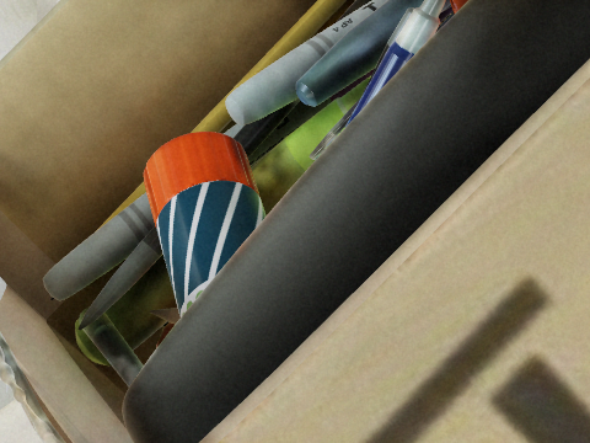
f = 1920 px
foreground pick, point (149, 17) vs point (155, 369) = point (155, 369)
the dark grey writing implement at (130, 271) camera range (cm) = 47.5
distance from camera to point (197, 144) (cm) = 44.9
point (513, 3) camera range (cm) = 38.3
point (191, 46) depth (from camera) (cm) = 49.8
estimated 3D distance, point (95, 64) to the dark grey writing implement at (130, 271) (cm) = 5.5
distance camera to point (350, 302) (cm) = 30.9
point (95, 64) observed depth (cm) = 49.0
